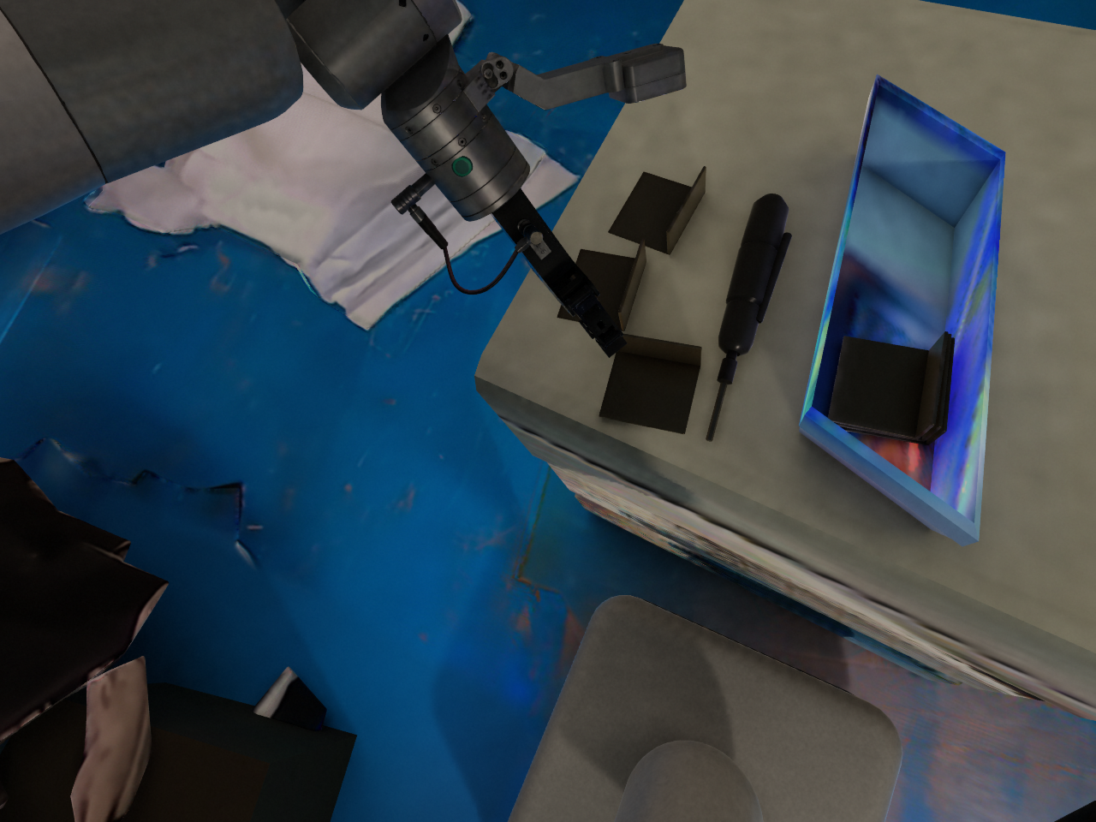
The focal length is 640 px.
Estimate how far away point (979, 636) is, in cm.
55.9
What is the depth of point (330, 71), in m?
0.346
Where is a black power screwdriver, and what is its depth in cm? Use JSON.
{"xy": [733, 342], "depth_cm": 56.2}
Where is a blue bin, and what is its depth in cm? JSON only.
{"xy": [889, 288], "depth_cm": 57.4}
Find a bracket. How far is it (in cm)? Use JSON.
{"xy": [668, 387], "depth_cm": 58.8}
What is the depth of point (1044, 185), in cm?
57.9
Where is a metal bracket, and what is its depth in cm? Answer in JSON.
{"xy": [905, 392], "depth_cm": 53.3}
